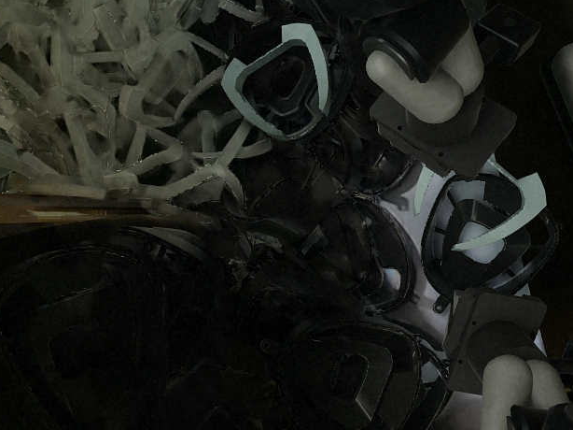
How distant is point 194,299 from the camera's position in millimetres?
531

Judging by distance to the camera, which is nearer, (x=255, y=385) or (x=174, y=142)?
(x=255, y=385)

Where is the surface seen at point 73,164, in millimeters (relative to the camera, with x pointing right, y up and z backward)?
(-237, 56, -657)

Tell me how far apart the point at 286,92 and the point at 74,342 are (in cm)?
37.7

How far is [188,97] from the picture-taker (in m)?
0.687

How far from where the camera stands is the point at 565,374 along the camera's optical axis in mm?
543

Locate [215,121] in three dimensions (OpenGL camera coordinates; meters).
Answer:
(-0.085, 0.111, -0.700)

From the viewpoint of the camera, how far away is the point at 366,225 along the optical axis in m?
0.664

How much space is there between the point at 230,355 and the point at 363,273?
16.6 cm

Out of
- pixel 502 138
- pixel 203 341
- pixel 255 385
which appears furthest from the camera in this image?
pixel 255 385

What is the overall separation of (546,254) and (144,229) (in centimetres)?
40.4

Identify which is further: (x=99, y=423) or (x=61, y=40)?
(x=61, y=40)

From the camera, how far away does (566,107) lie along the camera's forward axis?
119.3 centimetres

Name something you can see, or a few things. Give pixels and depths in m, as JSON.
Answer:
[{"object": "pale curved insert", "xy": [534, 188], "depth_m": 0.551}]

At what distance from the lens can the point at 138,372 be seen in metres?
0.460

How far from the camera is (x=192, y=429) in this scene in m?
0.500

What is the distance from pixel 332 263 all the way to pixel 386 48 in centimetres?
32.7

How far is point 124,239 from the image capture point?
493mm
